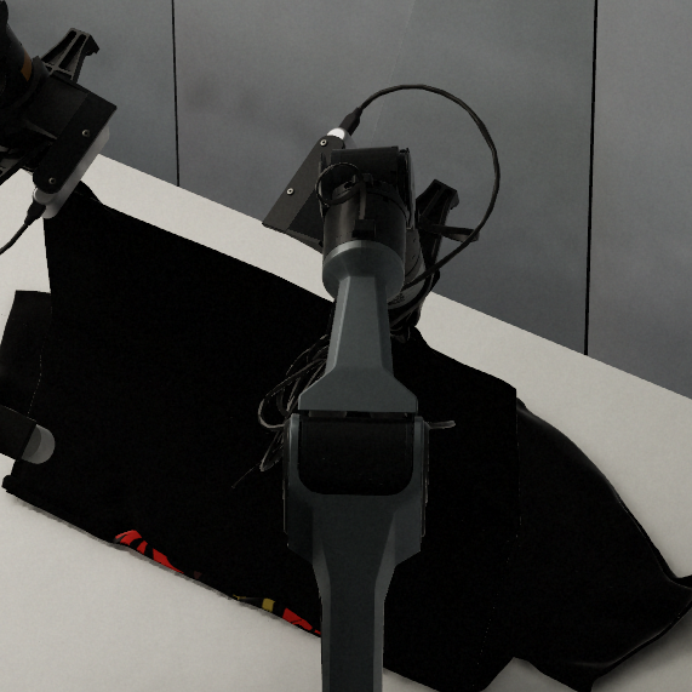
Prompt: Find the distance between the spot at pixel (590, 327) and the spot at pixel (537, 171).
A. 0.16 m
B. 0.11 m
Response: A

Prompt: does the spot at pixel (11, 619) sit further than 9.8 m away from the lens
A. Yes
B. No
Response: B

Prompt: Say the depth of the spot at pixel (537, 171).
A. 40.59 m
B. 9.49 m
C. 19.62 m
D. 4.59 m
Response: D

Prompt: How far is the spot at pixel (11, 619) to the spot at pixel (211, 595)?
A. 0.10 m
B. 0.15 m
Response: B

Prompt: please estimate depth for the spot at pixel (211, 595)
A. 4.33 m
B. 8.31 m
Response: A

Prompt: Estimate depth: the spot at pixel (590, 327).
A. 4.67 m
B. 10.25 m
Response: A

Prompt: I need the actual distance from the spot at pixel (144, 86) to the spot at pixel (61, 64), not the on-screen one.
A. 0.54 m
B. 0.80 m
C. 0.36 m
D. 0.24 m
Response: A

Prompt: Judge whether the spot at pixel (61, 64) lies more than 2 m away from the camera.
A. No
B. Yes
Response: B

